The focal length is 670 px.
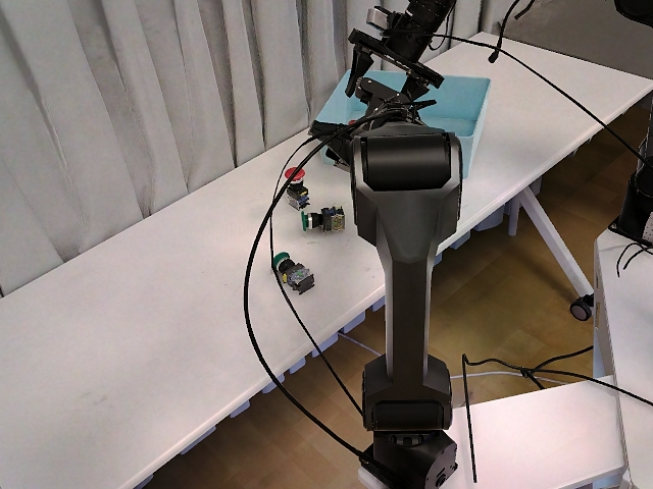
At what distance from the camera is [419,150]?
57.4cm

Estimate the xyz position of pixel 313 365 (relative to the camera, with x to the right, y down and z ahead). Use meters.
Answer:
(-0.036, 0.345, 1.913)

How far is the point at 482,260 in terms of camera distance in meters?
2.18

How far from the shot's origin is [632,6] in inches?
33.81

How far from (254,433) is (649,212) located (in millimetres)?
1133

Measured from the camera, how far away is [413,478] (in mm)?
762

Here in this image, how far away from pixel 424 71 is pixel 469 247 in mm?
1283

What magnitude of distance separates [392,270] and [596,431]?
17.61 inches

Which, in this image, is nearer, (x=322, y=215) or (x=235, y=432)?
(x=322, y=215)

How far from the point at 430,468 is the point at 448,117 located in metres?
0.92

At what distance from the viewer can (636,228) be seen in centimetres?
108.0

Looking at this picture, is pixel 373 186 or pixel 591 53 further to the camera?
pixel 591 53

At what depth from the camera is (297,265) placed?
1.12 m

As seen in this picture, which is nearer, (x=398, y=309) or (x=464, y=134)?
(x=398, y=309)

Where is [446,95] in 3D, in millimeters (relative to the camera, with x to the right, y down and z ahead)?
(259, -323, 1449)

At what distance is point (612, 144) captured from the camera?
102.44 inches

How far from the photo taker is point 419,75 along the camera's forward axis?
1.04m
